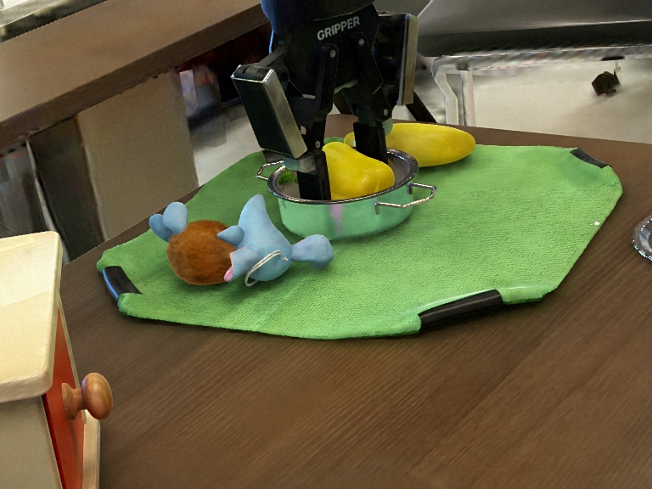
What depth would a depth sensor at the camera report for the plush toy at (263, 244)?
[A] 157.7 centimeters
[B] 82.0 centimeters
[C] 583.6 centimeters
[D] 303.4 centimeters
B
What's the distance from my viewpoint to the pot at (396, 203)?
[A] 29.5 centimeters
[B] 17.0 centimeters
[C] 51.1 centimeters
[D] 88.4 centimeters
D
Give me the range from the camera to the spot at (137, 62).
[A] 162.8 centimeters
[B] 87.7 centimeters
B
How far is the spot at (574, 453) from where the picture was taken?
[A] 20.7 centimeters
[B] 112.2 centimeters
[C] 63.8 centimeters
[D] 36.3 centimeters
C
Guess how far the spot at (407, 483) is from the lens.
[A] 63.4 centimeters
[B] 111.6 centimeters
A
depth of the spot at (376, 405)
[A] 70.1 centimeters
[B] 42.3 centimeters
A
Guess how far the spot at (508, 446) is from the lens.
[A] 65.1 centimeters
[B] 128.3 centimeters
A
